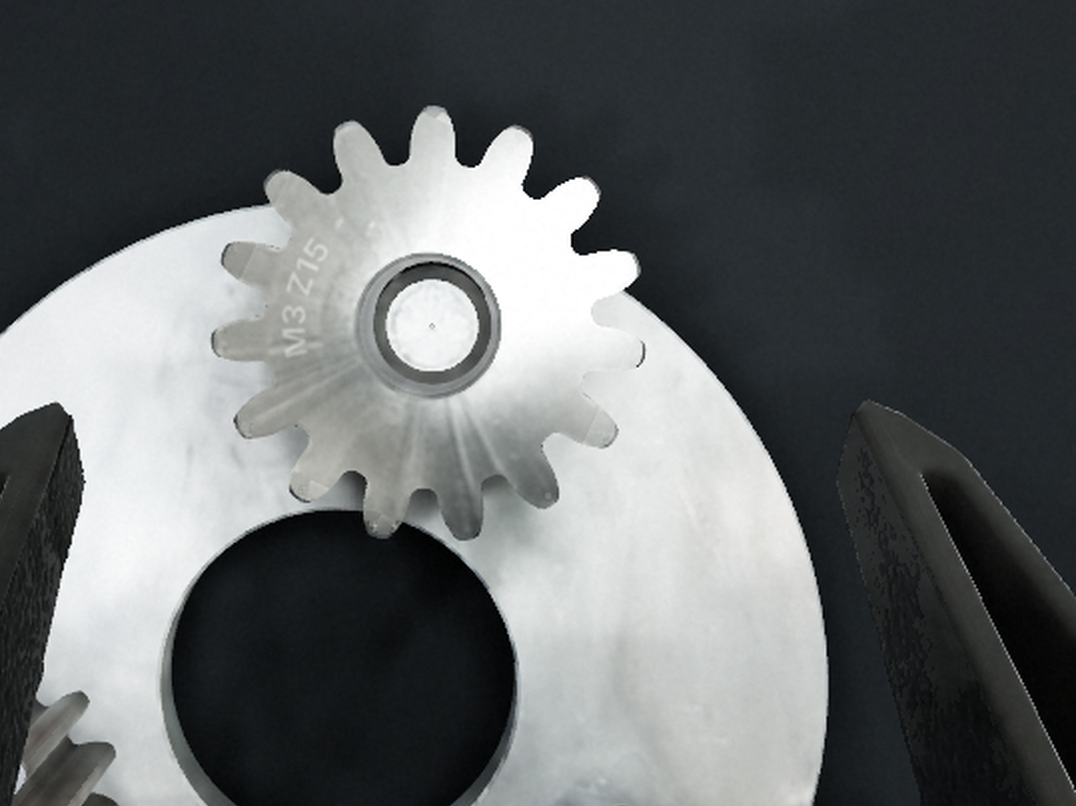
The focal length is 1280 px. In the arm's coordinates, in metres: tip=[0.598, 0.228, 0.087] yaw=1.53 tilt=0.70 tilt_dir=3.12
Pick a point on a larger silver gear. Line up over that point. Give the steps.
Larger silver gear: pixel (488, 423)
Spot straight below the gripper: (460, 400)
Gap right in the picture ≈ 0.003 m
Gap up in the picture ≈ -0.003 m
Picture right, in the arm's axes = (cos(yaw), sin(yaw)) = (cos(1.53), sin(1.53)) = (0.041, 0.999)
Picture up, in the arm's axes = (-sin(yaw), cos(yaw)) = (-0.999, 0.041)
Move = gap right · picture right + gap up · picture up = 0.003 · (0.041, 0.999) + (-0.003) · (-0.999, 0.041) = (0.003, 0.003) m
New position = tip + move = (0.598, 0.228) + (0.003, 0.003) = (0.601, 0.231) m
Distance to move = √(0.003² + 0.003²) = 0.004 m
Lined up before the move (within 0.02 m)? 0.004 < 0.02, so yes
